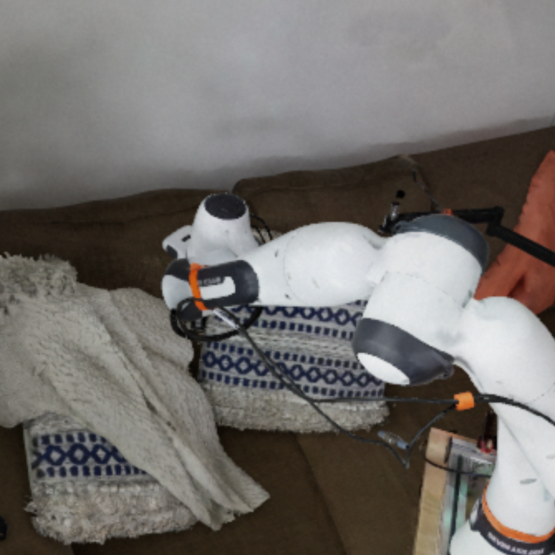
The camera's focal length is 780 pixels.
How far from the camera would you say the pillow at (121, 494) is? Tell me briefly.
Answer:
I'd say 1.46 m.
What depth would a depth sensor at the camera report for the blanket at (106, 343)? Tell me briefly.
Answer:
That's 1.48 m.
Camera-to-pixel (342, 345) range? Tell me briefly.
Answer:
1.82 m from the camera.
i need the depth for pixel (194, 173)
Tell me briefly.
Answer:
It's about 2.07 m away.
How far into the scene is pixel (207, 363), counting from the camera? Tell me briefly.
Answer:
Its depth is about 1.81 m.
